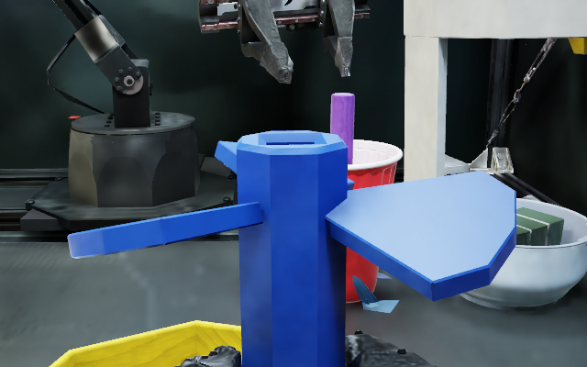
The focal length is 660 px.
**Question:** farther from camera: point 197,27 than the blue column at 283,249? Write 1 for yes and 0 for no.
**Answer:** 1

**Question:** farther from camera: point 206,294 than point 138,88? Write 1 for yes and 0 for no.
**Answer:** 0

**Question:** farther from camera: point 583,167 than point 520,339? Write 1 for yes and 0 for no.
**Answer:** 1

